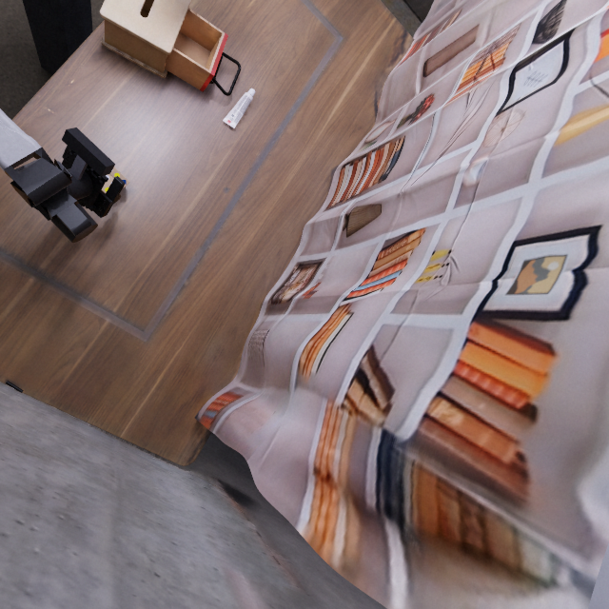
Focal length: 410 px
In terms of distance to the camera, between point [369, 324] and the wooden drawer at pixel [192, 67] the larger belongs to the wooden drawer at pixel [192, 67].
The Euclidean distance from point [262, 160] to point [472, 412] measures 92.5 cm.
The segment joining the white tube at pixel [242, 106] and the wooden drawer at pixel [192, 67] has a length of 15.2 cm.
